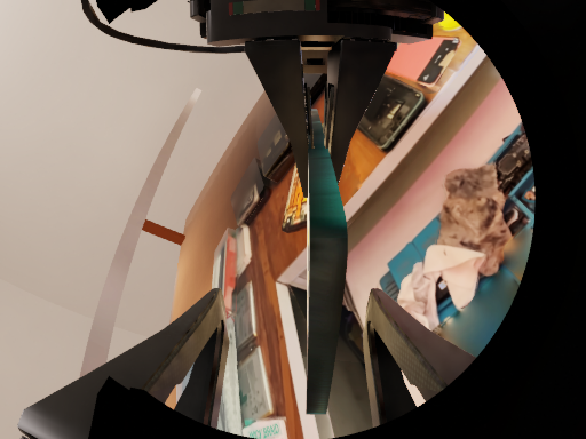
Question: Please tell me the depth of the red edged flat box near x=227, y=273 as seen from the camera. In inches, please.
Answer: 18.4 in

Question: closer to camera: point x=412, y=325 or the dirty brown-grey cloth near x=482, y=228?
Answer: Point x=412, y=325

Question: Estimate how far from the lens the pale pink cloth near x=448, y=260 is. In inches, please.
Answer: 10.7 in

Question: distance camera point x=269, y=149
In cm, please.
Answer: 51.7 cm

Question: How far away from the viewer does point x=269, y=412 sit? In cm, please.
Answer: 26.9 cm

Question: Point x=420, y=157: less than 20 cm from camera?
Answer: No

